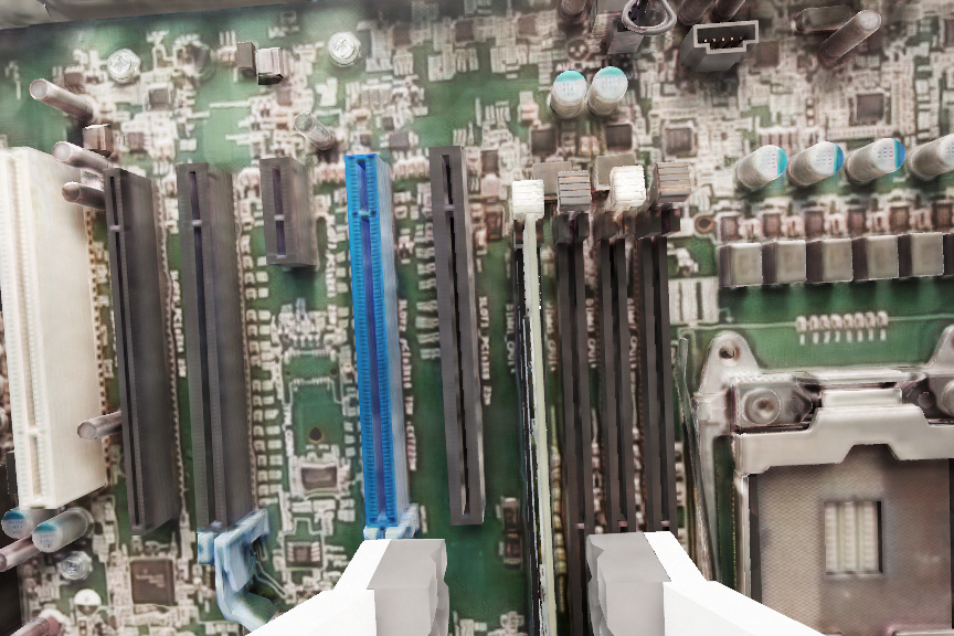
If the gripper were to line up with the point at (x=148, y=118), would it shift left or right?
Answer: Left.
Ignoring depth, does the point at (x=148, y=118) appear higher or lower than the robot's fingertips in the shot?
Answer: Higher.
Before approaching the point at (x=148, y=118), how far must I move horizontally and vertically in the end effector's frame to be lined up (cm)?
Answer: Left 9.6 cm, then up 9.8 cm.
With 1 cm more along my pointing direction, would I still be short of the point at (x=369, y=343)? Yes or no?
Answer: Yes.
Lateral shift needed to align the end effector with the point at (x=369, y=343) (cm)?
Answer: Left 3.5 cm.
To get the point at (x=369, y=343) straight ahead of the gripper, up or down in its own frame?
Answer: Up.
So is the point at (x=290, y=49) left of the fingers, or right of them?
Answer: Left.
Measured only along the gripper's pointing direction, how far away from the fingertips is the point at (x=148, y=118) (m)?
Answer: Approximately 0.033 m.
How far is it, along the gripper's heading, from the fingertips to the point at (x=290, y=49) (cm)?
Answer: Approximately 3.3 cm.
